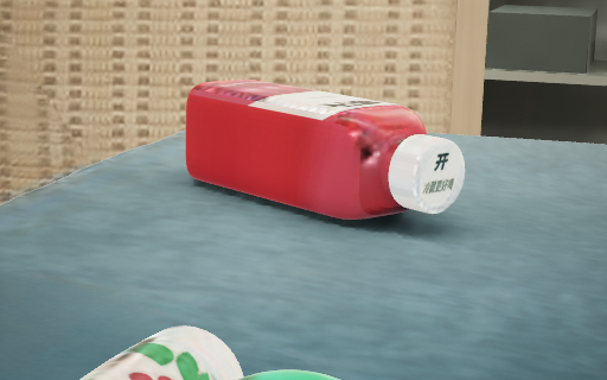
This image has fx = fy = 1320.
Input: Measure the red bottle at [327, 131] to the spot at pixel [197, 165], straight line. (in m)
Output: 0.122 meters
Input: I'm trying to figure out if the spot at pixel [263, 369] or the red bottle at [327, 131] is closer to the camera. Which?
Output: the spot at pixel [263, 369]
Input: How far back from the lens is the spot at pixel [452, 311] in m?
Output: 0.553 meters
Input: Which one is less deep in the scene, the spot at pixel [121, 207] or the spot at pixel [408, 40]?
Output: the spot at pixel [121, 207]
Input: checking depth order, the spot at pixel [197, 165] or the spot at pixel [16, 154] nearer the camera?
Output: the spot at pixel [197, 165]
